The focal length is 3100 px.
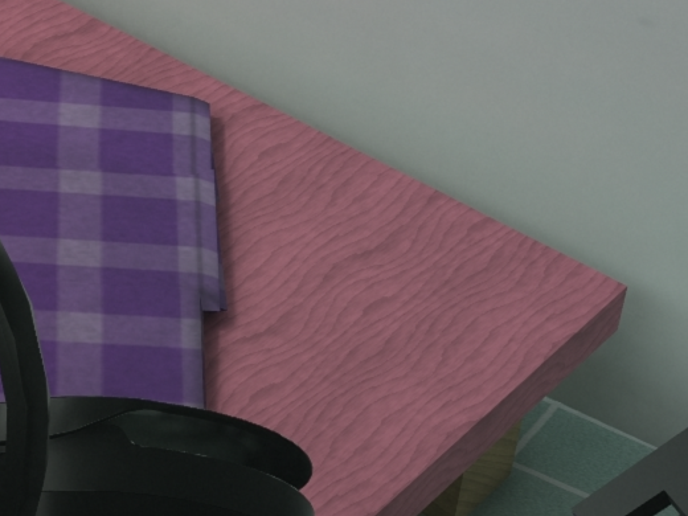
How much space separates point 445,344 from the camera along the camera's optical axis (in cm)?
104.8

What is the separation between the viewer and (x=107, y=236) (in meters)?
1.057

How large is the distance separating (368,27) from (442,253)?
10.2 centimetres

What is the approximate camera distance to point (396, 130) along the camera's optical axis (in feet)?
3.801

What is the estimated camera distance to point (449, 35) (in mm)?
1124

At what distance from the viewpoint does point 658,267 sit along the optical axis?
1.127 metres

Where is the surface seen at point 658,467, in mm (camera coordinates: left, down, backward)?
(-54, 36, -536)

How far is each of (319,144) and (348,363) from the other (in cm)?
12.4

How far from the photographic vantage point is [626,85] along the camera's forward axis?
109.5 centimetres

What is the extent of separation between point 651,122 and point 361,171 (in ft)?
0.350

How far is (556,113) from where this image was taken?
1.116 m

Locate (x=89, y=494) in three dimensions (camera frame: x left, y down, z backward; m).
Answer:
(0.037, 0.034, -0.449)

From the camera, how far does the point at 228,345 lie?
3.389ft

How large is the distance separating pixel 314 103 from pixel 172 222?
124 millimetres

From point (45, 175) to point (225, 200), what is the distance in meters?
0.065

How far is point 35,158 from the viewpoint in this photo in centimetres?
108.7

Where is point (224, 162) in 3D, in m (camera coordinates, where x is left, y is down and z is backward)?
(0.043, -0.035, -1.115)
